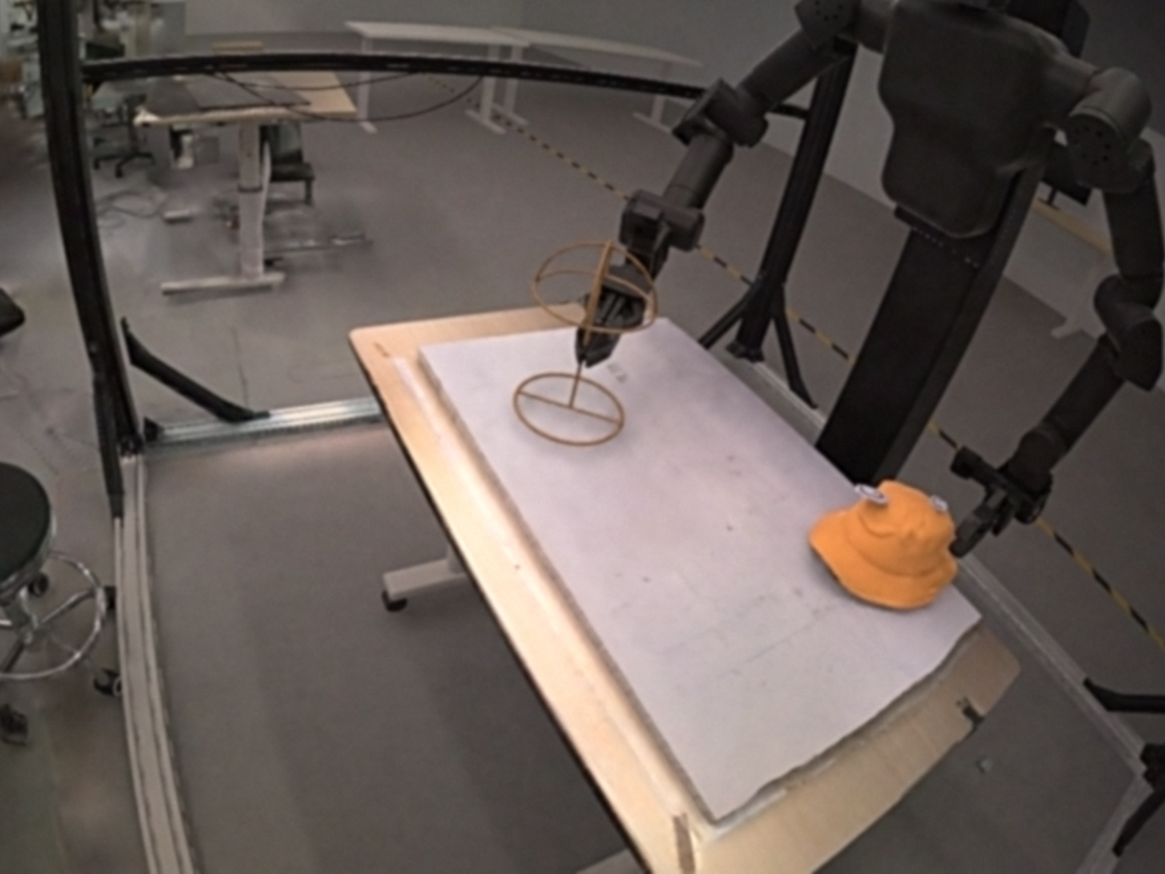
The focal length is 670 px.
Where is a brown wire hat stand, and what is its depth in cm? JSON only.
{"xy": [604, 264], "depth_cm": 81.2}
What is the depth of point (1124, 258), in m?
0.617
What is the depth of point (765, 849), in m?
0.467
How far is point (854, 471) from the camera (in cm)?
115.6
